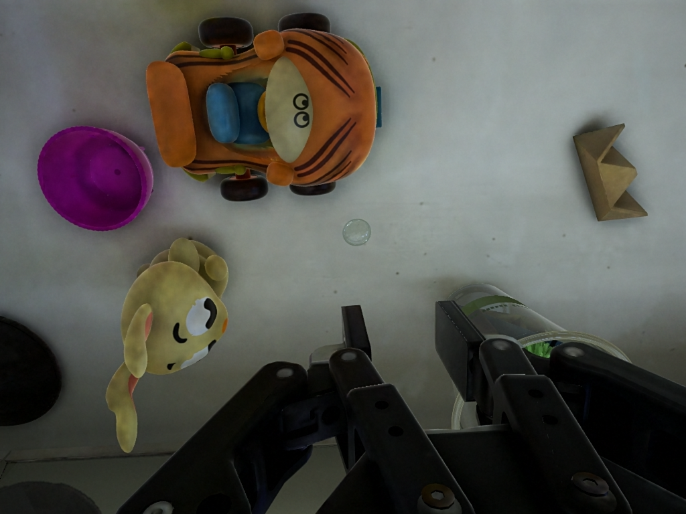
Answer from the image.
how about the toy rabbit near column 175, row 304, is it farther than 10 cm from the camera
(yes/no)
Yes.

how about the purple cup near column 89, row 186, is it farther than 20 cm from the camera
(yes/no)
Yes.

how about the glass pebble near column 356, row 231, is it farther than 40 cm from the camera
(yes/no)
No.

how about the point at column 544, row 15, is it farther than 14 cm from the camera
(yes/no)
Yes.

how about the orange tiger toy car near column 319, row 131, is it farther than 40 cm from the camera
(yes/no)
No.

